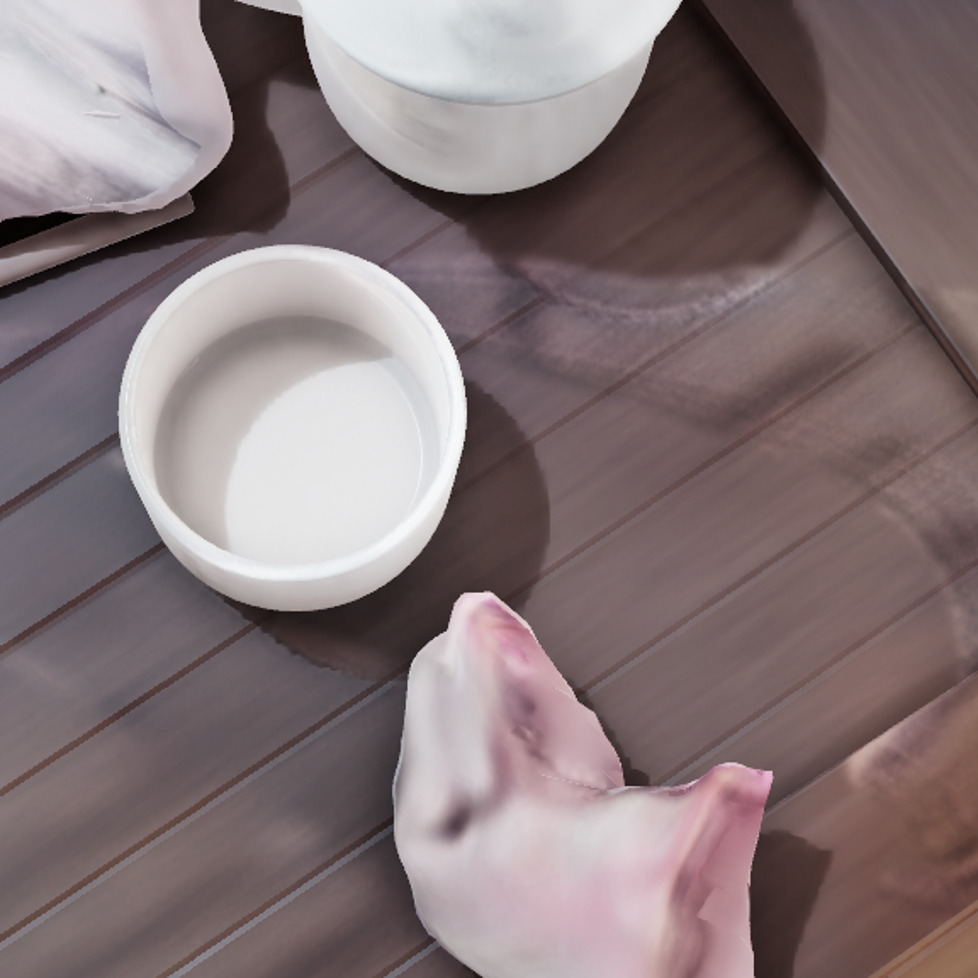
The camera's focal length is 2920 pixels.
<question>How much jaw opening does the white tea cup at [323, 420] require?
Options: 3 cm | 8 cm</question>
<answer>8 cm</answer>
